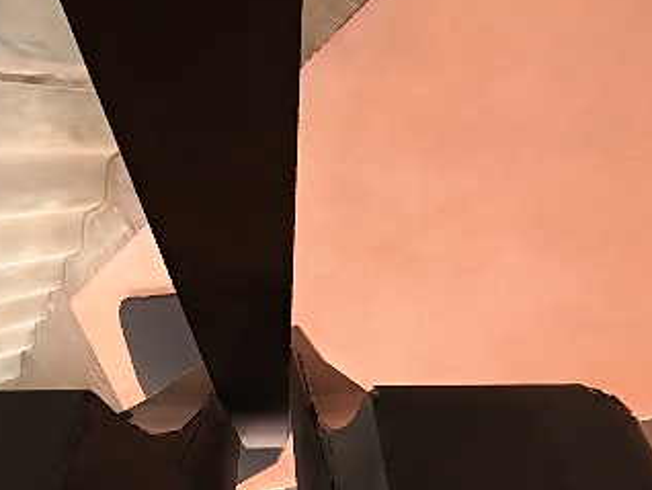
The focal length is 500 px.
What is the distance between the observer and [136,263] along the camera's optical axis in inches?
8.72

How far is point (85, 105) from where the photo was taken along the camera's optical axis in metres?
0.389

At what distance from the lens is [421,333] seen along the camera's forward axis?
151 millimetres

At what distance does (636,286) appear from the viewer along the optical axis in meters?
0.119

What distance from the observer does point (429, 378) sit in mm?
152

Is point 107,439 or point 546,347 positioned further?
point 546,347

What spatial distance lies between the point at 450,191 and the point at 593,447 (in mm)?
109

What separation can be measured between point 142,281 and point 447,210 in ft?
0.479

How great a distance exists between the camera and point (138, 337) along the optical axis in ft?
0.754

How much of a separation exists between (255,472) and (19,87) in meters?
0.307

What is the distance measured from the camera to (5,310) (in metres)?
0.549

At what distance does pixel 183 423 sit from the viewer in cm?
7.0

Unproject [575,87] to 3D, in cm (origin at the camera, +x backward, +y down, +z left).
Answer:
(-11.9, -3.5, -5.5)

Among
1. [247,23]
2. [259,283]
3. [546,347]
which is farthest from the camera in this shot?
[546,347]

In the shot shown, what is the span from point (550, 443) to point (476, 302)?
4.29 inches

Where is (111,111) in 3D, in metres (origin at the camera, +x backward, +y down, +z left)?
(-0.033, -0.009, 0.014)
